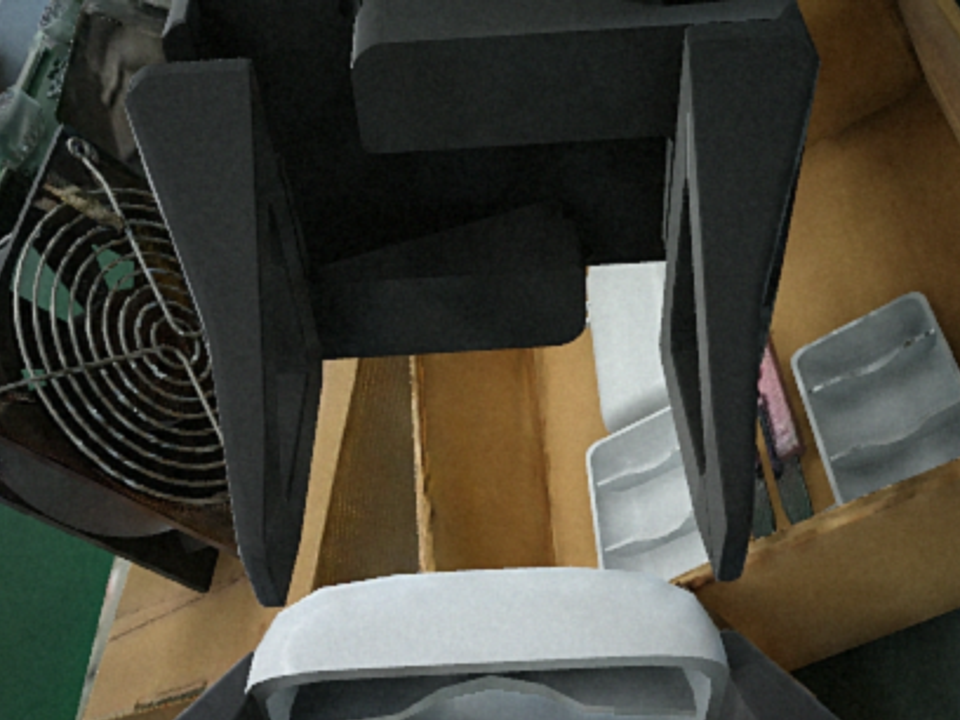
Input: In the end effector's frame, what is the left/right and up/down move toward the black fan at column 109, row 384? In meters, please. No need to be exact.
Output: left: 0.12 meters, down: 0.09 meters
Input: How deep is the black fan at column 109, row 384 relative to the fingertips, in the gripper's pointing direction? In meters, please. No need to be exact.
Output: 0.24 meters
